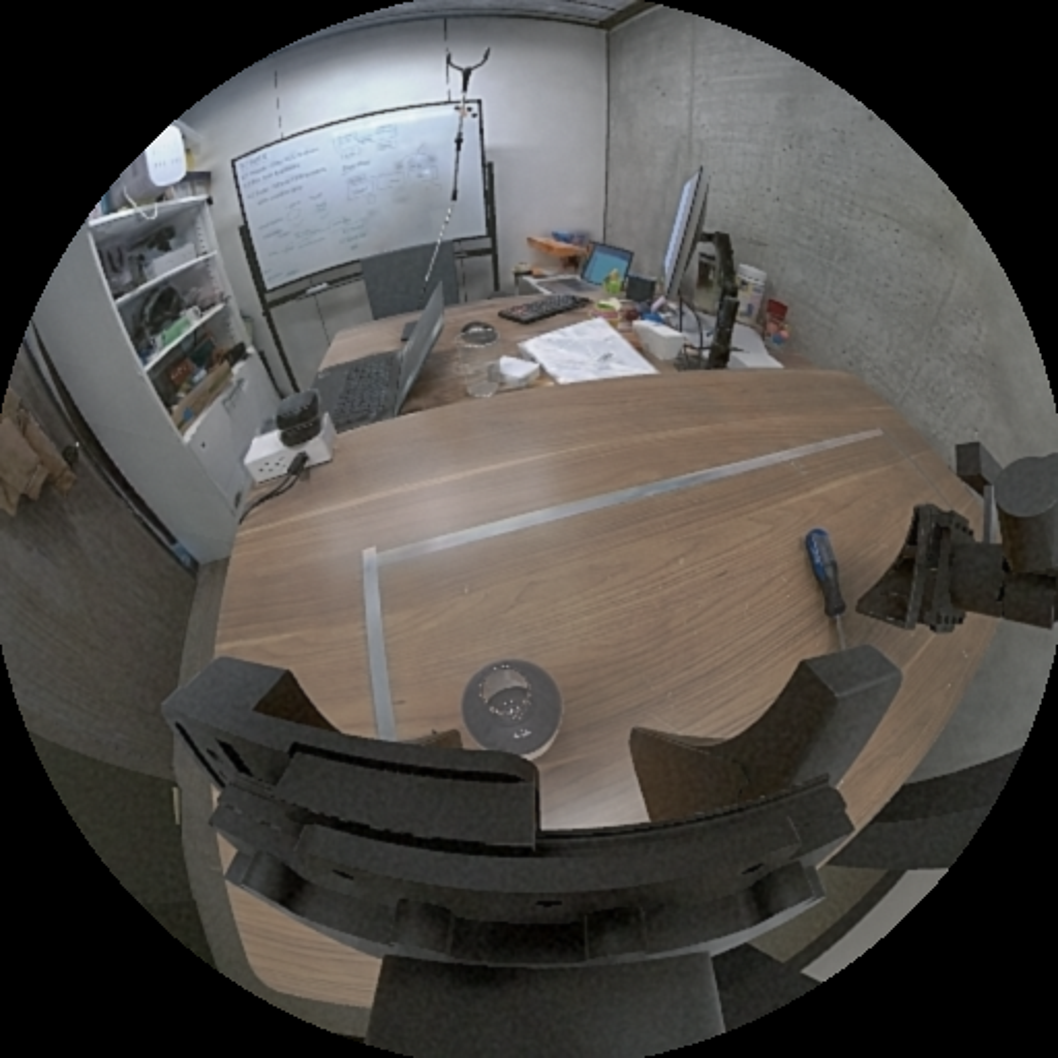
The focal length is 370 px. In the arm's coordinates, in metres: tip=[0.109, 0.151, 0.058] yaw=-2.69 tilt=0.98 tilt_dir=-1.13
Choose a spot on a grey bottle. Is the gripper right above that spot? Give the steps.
Grey bottle: at (509, 691)
Where the gripper would land: (542, 756)
Error right in the picture ≈ -0.027 m
Error up in the picture ≈ 0.055 m
Picture right, in the arm's axes = (cos(yaw), sin(yaw)) = (cos(-2.69), sin(-2.69)) = (-0.900, -0.436)
Picture up, in the arm's axes = (-sin(yaw), cos(yaw)) = (0.436, -0.900)
Move = error right × picture right + error up × picture up = -0.027 × (-0.900, -0.436) + 0.055 × (0.436, -0.900) = (0.048, -0.038) m
Goal = tip + move = (0.109, 0.151) + (0.048, -0.038) = (0.157, 0.113) m
Length of the move = √(0.048² + (-0.038)²) = 0.061 m
Lined up (within 0.02 m)? 0.061 ≥ 0.02, so no
